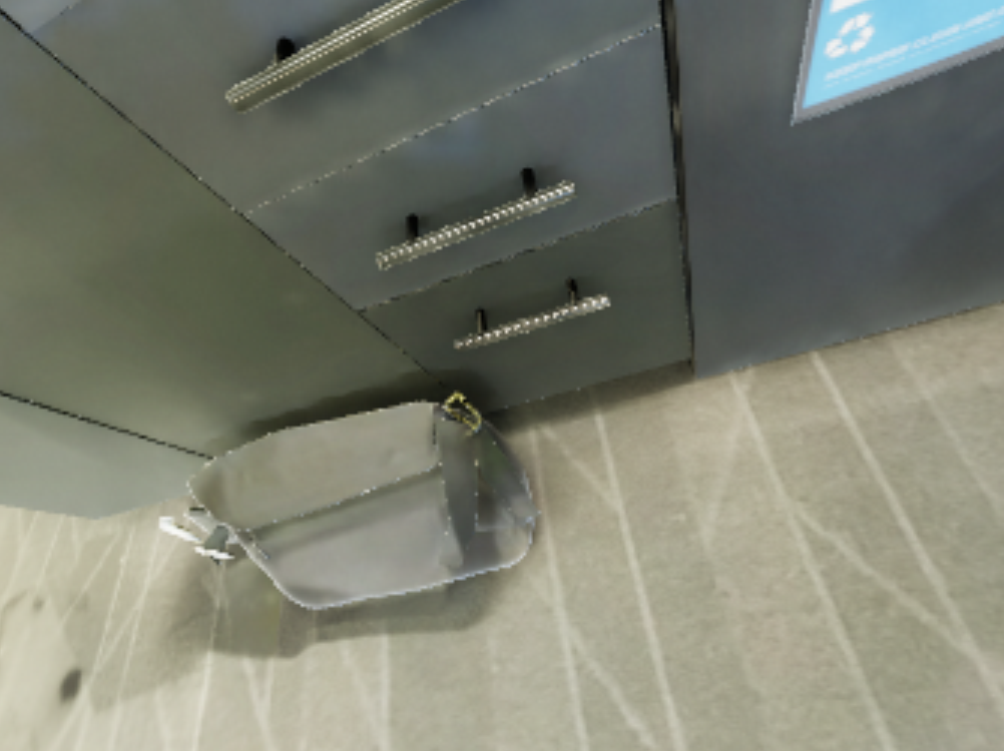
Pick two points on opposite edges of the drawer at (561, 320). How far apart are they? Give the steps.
Physical span ≈ 30.4 cm
Edge pixels: (426, 369), (684, 277)
Span in the image = √((684 − 426)² + (369 − 277)²) = 274 px
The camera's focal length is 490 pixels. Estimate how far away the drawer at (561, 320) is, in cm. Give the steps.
Distance = focal length × physical span / span in the image = 490 × 30.4 / 274 = 54.4 cm
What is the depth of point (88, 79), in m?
0.27
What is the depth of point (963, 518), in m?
0.54
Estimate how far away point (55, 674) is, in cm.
92.7
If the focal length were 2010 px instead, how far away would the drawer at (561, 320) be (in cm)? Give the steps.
Distance = focal length × physical span / span in the image = 2010 × 30.4 / 274 = 223.0 cm
